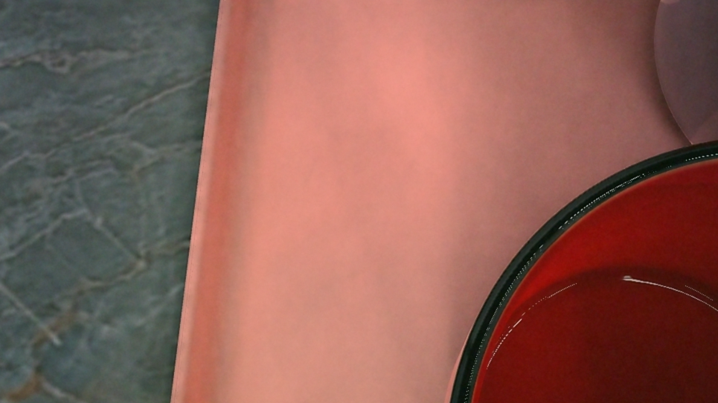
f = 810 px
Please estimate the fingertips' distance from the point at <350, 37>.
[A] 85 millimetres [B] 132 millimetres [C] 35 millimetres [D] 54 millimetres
[B]

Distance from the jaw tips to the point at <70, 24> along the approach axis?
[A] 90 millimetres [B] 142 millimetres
[B]

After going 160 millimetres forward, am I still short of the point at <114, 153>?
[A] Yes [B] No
[B]

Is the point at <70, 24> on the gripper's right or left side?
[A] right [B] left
[B]

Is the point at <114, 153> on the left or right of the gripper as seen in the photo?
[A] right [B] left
[B]

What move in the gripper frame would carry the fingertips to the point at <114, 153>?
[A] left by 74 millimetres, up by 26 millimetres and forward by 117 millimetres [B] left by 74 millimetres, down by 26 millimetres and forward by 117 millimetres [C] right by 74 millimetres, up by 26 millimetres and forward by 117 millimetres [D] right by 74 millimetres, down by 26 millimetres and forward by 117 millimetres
[B]

